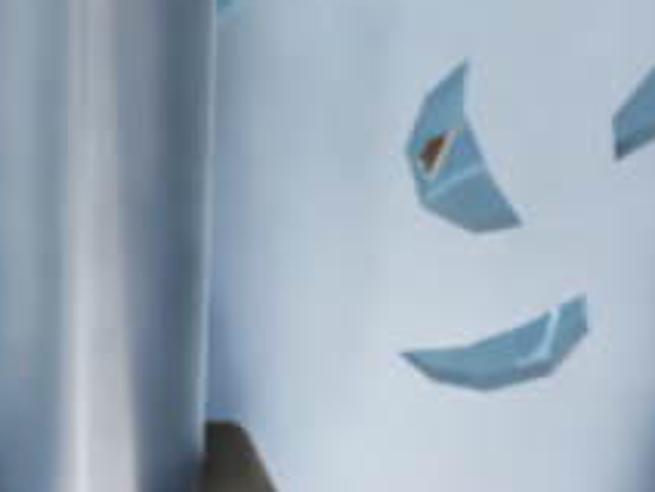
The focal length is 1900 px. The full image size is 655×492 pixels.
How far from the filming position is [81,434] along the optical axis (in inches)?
4.38

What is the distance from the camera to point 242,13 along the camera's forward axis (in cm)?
11.5

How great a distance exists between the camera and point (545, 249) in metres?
0.13

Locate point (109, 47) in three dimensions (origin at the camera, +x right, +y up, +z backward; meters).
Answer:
(-0.011, 0.010, -0.098)

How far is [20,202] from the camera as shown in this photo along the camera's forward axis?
10.3 cm

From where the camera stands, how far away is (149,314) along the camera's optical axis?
10.9 centimetres

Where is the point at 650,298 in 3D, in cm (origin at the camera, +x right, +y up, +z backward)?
(2.1, -0.4, -13.0)

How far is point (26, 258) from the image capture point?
0.10 meters

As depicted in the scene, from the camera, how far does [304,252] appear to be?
0.410 ft

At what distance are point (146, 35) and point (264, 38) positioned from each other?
0.02 meters

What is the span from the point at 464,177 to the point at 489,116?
0.05 m

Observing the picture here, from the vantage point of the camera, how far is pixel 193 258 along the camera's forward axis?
110mm

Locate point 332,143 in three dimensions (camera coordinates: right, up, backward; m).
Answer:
(0.000, 0.006, -0.121)

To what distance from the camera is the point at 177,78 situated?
102 mm
